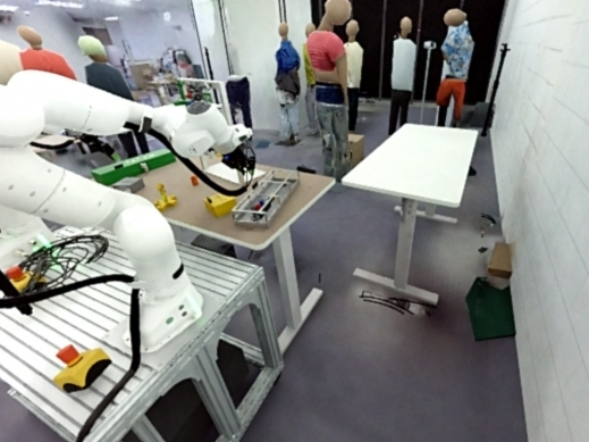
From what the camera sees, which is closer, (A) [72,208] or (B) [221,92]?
(A) [72,208]

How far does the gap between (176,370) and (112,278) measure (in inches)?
12.18

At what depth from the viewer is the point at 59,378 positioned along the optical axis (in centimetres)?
82.8

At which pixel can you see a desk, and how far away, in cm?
(426,167), 151.4 cm

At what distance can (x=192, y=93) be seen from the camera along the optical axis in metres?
1.288

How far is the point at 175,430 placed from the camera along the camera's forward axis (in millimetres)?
1136

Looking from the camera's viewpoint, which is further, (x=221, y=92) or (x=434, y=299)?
(x=434, y=299)

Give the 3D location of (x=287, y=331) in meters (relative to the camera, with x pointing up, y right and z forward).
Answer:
(-0.635, 0.005, 1.721)

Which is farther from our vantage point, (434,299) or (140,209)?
(434,299)

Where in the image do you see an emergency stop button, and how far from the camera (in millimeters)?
(95, 361), 855 millimeters

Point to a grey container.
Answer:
[268,188]

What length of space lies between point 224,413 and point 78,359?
1.824 ft

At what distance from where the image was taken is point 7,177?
62.7 cm

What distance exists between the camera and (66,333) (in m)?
1.033

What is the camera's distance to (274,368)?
1.431 meters

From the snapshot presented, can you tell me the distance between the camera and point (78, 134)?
1425 mm

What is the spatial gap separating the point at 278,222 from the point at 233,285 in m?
0.279

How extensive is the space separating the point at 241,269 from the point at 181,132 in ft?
1.768

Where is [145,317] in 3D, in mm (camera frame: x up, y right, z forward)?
(-264, -391, 909)

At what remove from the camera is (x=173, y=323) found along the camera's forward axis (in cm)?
94.2
